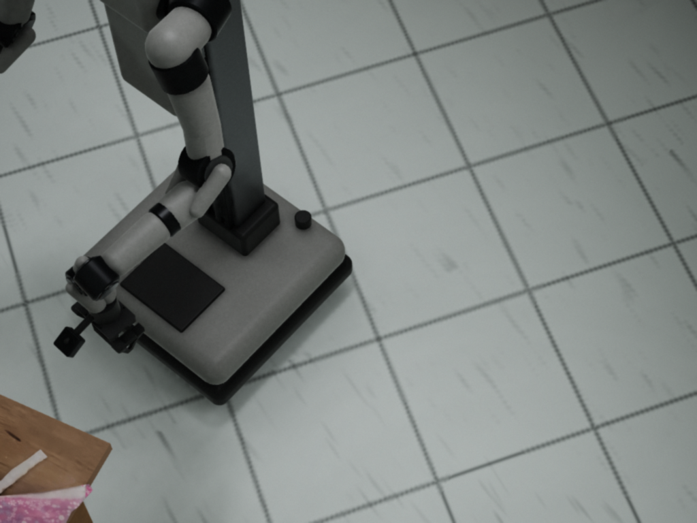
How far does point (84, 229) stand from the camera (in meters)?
3.813

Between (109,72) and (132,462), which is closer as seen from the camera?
(132,462)

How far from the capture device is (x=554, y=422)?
351.5cm

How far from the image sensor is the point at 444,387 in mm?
3567

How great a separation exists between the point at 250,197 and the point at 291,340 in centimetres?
41.1

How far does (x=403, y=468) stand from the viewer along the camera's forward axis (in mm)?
3464

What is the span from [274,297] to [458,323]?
1.577 feet

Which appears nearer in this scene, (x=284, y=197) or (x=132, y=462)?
(x=132, y=462)

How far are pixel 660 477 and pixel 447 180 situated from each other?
3.094 ft

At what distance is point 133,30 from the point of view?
274.2cm

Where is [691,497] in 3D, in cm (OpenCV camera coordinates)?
(78.1, 53.6, 341.4)

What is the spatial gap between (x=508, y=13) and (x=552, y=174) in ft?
1.779

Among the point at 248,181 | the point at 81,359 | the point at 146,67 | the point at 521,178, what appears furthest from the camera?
the point at 521,178

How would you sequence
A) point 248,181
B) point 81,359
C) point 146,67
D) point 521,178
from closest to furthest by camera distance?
point 146,67 → point 248,181 → point 81,359 → point 521,178

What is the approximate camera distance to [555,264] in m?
3.732

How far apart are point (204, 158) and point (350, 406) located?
1.067 m

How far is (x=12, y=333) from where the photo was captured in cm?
366.4

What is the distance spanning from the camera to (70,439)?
2.662 meters

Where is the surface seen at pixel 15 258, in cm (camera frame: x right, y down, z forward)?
(-83.5, -0.8, 377.3)

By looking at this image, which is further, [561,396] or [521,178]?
[521,178]

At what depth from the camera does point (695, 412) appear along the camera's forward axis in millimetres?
3521

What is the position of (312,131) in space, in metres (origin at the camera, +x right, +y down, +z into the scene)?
(-0.094, -0.343, 3.953)

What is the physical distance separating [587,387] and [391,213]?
2.206 ft
